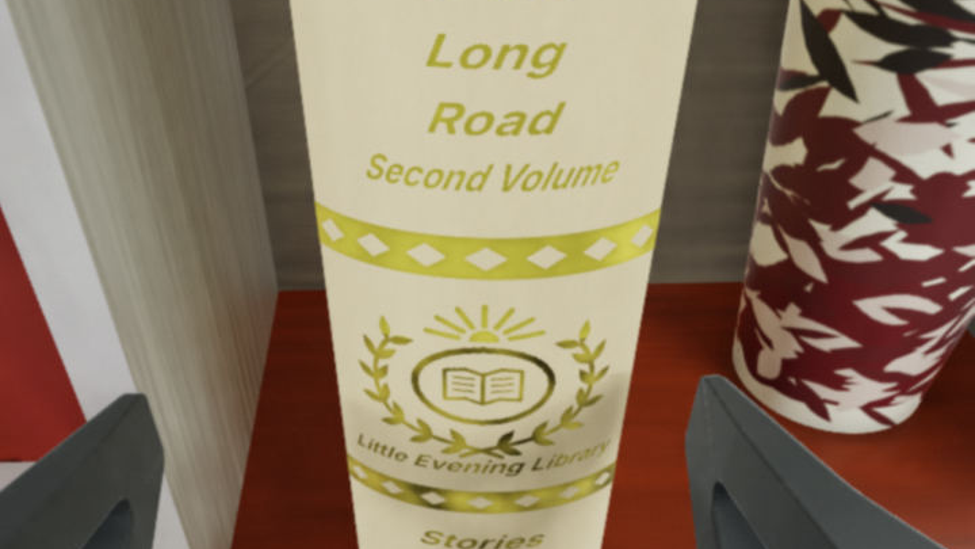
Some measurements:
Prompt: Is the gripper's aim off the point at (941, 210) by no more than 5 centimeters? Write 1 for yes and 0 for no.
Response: 0

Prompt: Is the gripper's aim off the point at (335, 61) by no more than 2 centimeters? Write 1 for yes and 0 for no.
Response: 0

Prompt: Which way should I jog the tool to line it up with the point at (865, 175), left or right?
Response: From what I can see, right.

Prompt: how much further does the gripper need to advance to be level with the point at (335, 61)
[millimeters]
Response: Roughly 9 millimeters.

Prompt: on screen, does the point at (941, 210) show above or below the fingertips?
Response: The point at (941, 210) appears above the fingertips in the image.

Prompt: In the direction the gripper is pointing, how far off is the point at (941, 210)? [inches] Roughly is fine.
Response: The point at (941, 210) is 4 inches ahead.

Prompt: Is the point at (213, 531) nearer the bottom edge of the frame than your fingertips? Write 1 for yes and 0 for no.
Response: 1.

